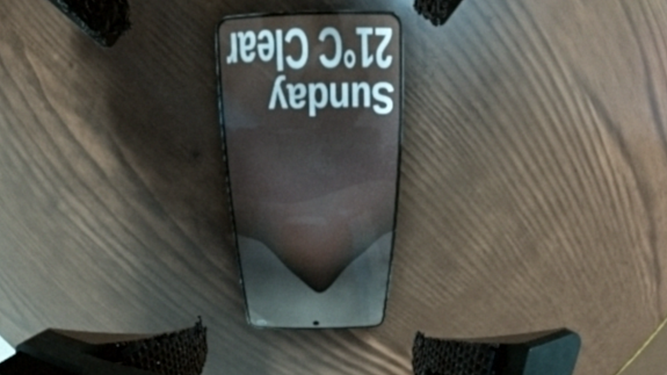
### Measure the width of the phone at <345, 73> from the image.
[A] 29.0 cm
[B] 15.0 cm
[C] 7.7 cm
[C]

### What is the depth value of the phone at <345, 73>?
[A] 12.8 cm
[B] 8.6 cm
[A]

